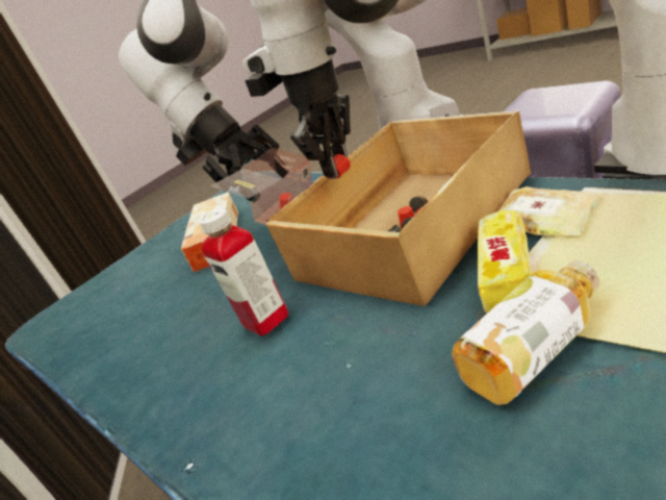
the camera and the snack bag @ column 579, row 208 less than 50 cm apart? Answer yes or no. no
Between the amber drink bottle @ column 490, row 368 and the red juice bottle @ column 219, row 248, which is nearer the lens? the amber drink bottle
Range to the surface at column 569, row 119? ~95 cm
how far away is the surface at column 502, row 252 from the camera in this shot ~64 cm
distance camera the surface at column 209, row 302 ~89 cm
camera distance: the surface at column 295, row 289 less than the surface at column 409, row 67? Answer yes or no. yes
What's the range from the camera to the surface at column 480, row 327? ~53 cm
